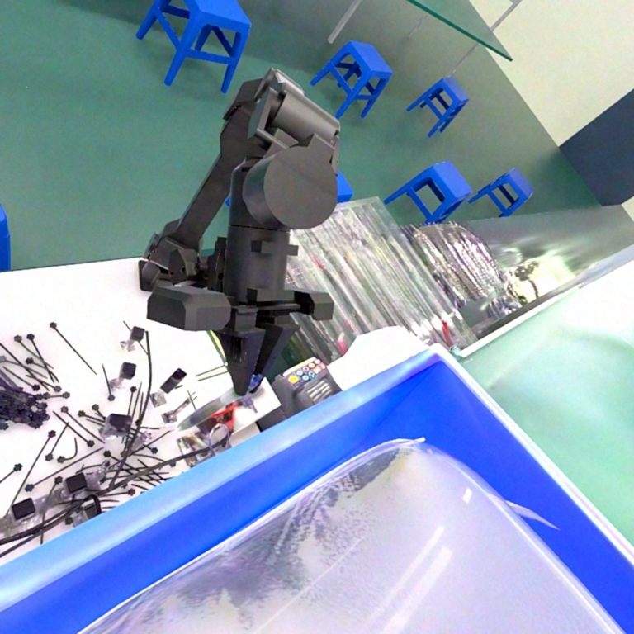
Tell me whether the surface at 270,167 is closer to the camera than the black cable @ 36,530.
Yes
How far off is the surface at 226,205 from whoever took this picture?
The surface at 226,205 sits about 2252 mm away.
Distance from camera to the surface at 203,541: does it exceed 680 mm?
No
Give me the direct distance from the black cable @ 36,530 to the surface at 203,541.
Looks like 338 mm.
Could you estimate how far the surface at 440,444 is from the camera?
It's 411 mm away.
